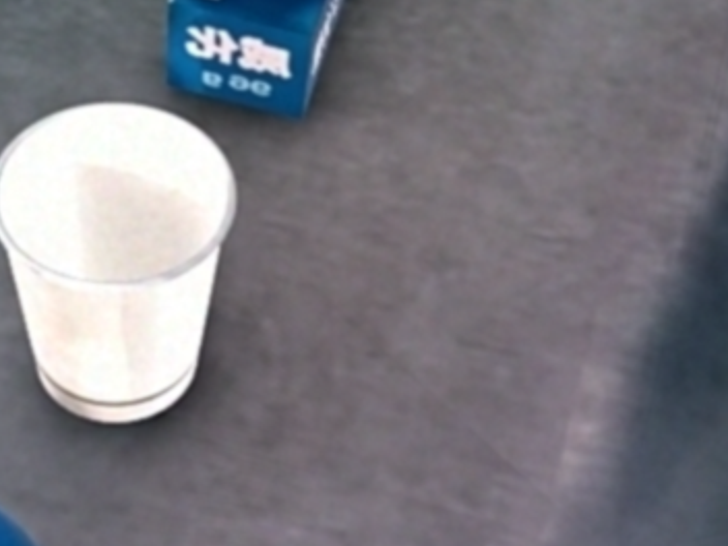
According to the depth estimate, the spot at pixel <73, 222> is 592 millimetres from the camera.
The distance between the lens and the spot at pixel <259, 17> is 650 millimetres.
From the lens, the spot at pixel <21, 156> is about 554 millimetres away.
